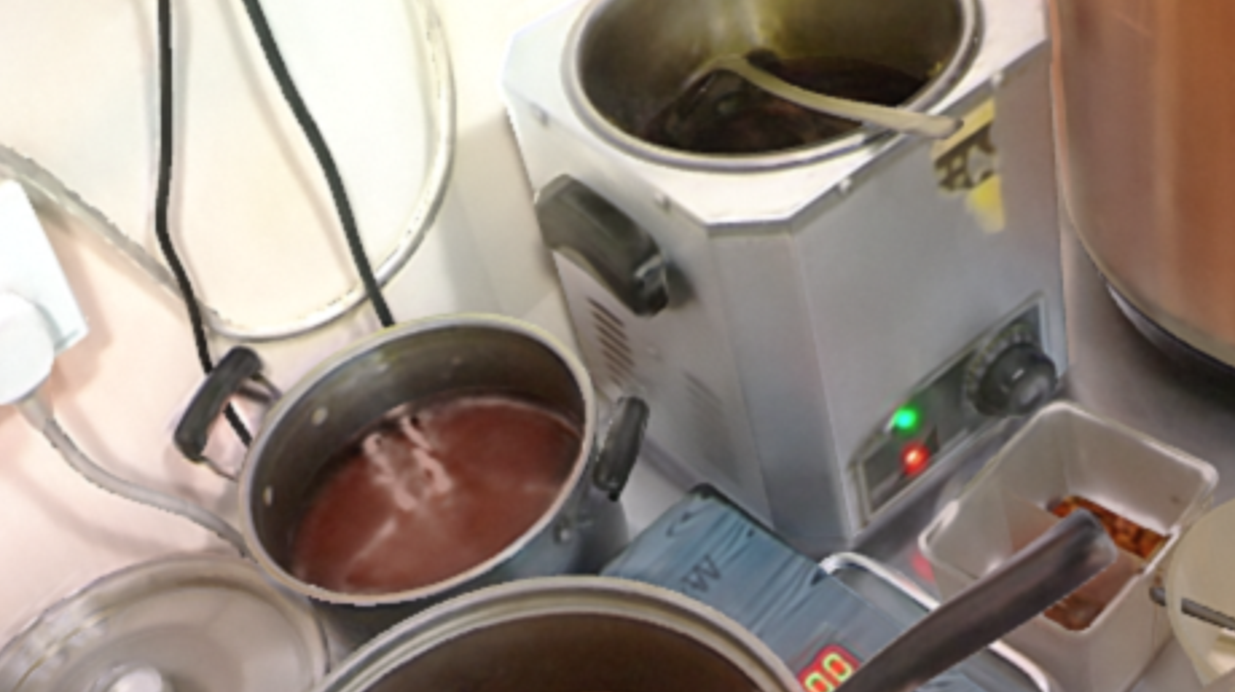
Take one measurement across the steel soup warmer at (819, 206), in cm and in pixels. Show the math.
Real span ≈ 27.4 cm
Edges: (567, 298), (1052, 123)
Apparent span = √((1052 − 567)² + (298 − 123)²) = 516 px
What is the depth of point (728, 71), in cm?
103.4
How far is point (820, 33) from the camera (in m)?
1.020
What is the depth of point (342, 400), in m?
1.004
